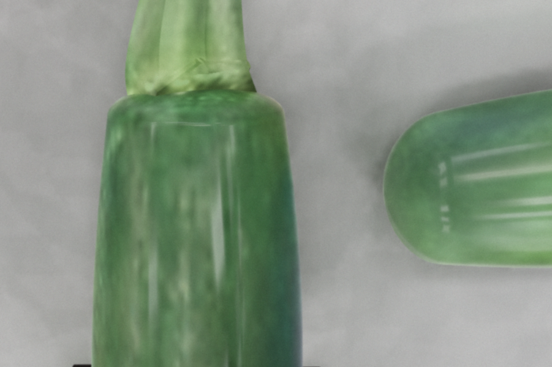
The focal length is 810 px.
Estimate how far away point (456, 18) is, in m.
0.182
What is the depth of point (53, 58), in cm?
18.6
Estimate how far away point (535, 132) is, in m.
0.158
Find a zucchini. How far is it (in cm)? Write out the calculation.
Position in the image: (201, 247)
Endpoints: (96, 219), (296, 219)
Span in the image = 296 - 96 = 200 px
Actual span ≈ 3.7 cm
Depth = focal length × actual span / span in the image = 810 × 3.7 / 200 = 15.0 cm
